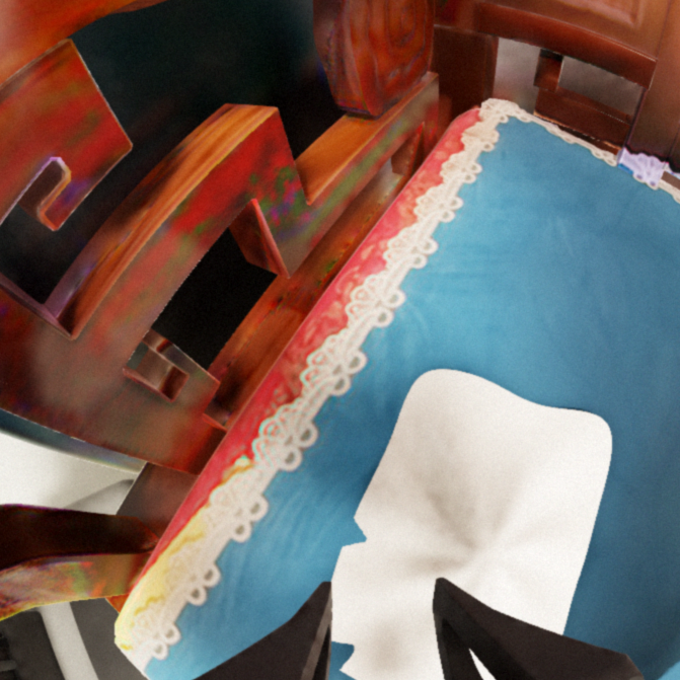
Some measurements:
Q1. Which one is deeper in the image, pixel column 302, row 616 or pixel column 127, row 569?
A1. Of the two, pixel column 127, row 569 and pixel column 302, row 616, the farther is pixel column 127, row 569.

Q2. Guess how far pixel column 309, row 51 is from the lens.
A2. The image puts pixel column 309, row 51 at a depth of 13.3 inches.

Q3. distance camera pixel column 613, row 18
A3. The depth of pixel column 613, row 18 is 6.8 inches.

